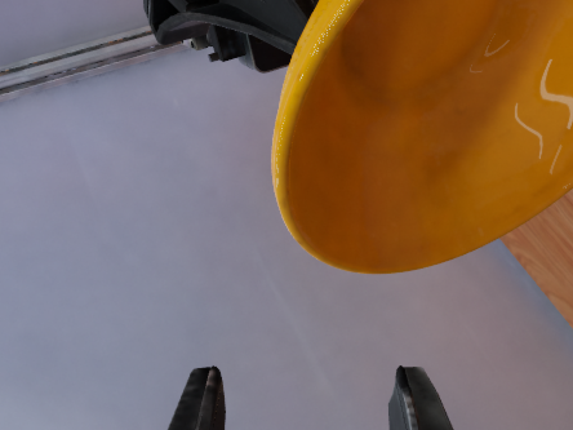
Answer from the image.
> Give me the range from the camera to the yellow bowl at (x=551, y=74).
214 mm
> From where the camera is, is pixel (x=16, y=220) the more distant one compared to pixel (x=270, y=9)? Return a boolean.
true
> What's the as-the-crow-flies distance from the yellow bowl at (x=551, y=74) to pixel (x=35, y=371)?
563 mm
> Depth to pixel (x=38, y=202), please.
767 mm
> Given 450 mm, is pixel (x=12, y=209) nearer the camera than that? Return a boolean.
false
